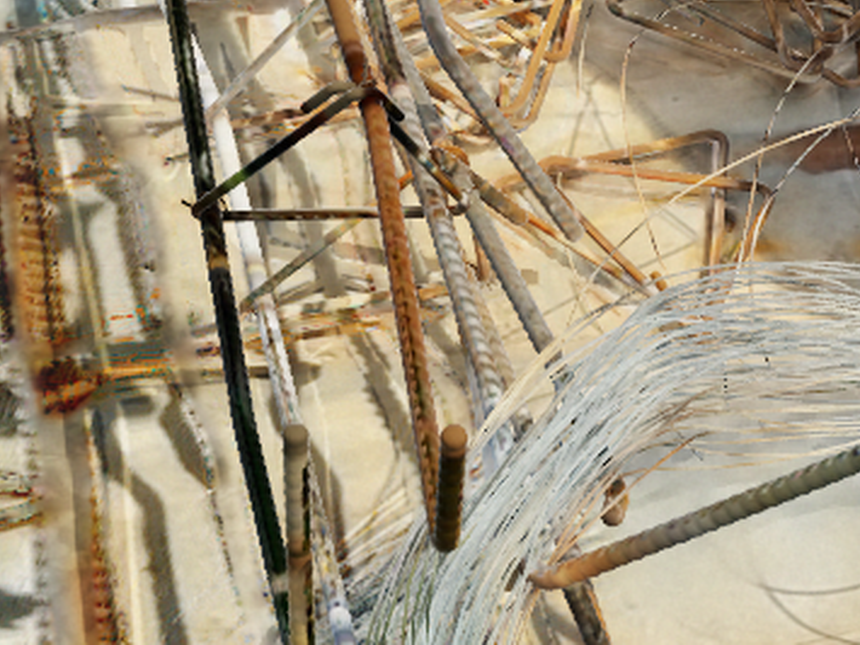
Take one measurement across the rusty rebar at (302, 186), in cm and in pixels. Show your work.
True span ≈ 11.8 cm
Endpoints: (191, 211), (430, 158)
Apparent span = √((430 - 191)² + (211 - 158)²) = 245 px
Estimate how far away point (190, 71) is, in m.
1.859
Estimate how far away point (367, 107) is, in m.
1.679
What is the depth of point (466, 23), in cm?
209.9
